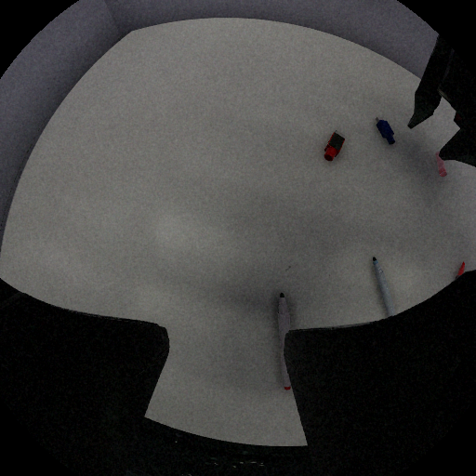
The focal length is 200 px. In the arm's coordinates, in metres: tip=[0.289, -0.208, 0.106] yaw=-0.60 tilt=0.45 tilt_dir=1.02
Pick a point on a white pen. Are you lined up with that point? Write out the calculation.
White pen: pixel (383, 280)
Spot straight below the gripper: (230, 300)
Error right in the picture ≈ 0.138 m
Error up in the picture ≈ 0.011 m
Picture right, in the arm's axes = (cos(yaw), sin(yaw)) = (cos(-0.60), sin(-0.60)) = (0.825, -0.565)
Picture up, in the arm's axes = (-sin(yaw), cos(yaw)) = (0.565, 0.825)
Move = error right · picture right + error up · picture up = 0.138 · (0.825, -0.565) + 0.011 · (0.565, 0.825) = (0.120, -0.069) m
New position = tip + move = (0.289, -0.208) + (0.120, -0.069) = (0.409, -0.277) m
Length of the move = √(0.120² + (-0.069)²) = 0.138 m
Lined up (within 0.02 m)? 0.138 ≥ 0.02, so no
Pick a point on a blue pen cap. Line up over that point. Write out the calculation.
Blue pen cap: pixel (380, 122)
Spot straight below the gripper: (230, 300)
Error right in the picture ≈ 0.183 m
Error up in the picture ≈ 0.195 m
Picture right, in the arm's axes = (cos(yaw), sin(yaw)) = (cos(-0.60), sin(-0.60)) = (0.825, -0.565)
Picture up, in the arm's axes = (-sin(yaw), cos(yaw)) = (0.565, 0.825)
Move = error right · picture right + error up · picture up = 0.183 · (0.825, -0.565) + 0.195 · (0.565, 0.825) = (0.261, 0.057) m
New position = tip + move = (0.289, -0.208) + (0.261, 0.057) = (0.550, -0.151) m
Length of the move = √(0.261² + 0.057²) = 0.267 m
Lined up before moving (within 0.02 m)? 0.267 ≥ 0.02, so no
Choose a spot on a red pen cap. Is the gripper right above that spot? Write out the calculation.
Red pen cap: pixel (330, 148)
Spot straight below the gripper: (230, 300)
Error right in the picture ≈ 0.095 m
Error up in the picture ≈ 0.138 m
Picture right, in the arm's axes = (cos(yaw), sin(yaw)) = (cos(-0.60), sin(-0.60)) = (0.825, -0.565)
Picture up, in the arm's axes = (-sin(yaw), cos(yaw)) = (0.565, 0.825)
Move = error right · picture right + error up · picture up = 0.095 · (0.825, -0.565) + 0.138 · (0.565, 0.825) = (0.156, 0.060) m
New position = tip + move = (0.289, -0.208) + (0.156, 0.060) = (0.445, -0.148) m
Length of the move = √(0.156² + 0.060²) = 0.167 m
Lined up (within 0.02 m)? 0.167 ≥ 0.02, so no
